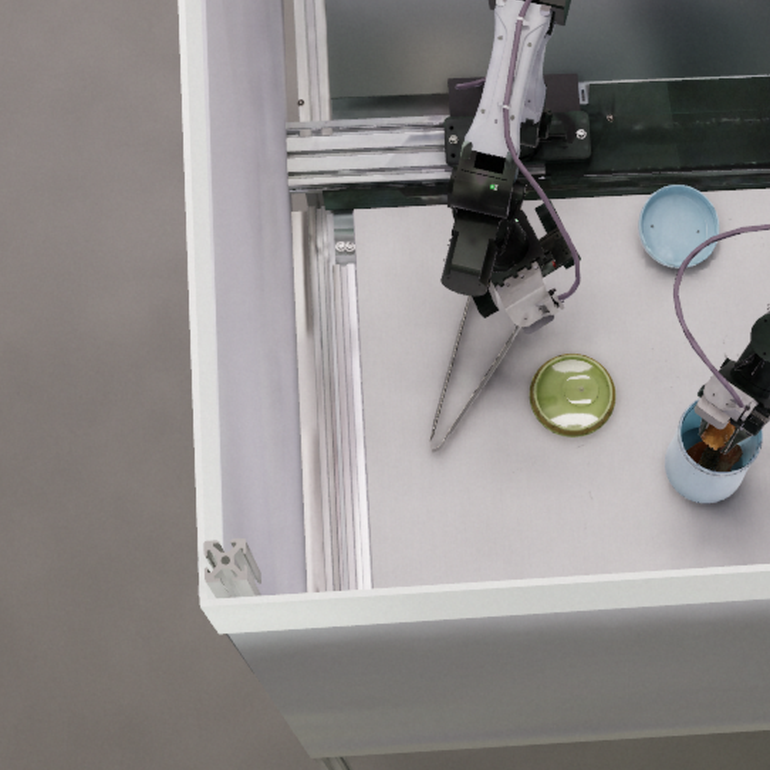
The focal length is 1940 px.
Edge to edge, how wide is the green round lid at pixel (580, 385)? 0.11 m
The green round lid at pixel (580, 385) is how far from the camera? 2.56 m
